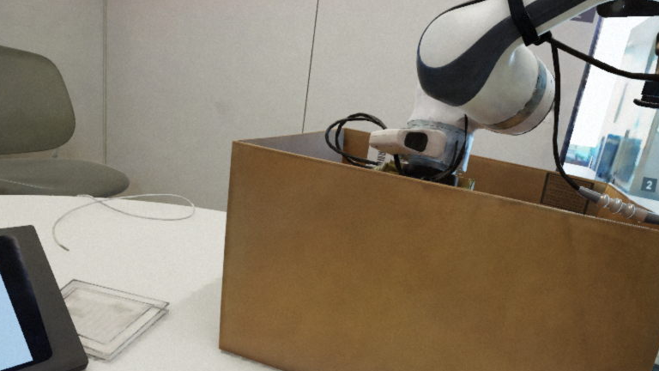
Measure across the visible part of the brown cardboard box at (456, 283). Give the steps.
Real size ≈ 45.9 cm
Opposite edges: (227, 206), (658, 352)
Size in the image = √((658 − 227)² + (352 − 206)²) = 455 px
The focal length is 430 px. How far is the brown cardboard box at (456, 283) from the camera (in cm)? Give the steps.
Distance from the camera = focal length × real size / size in the image = 430 × 45.9 / 455 = 43.4 cm
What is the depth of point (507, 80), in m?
0.438
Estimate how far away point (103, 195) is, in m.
1.635
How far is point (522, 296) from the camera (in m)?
0.425
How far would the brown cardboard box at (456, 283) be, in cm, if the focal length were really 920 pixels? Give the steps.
Distance from the camera = focal length × real size / size in the image = 920 × 45.9 / 455 = 92.8 cm
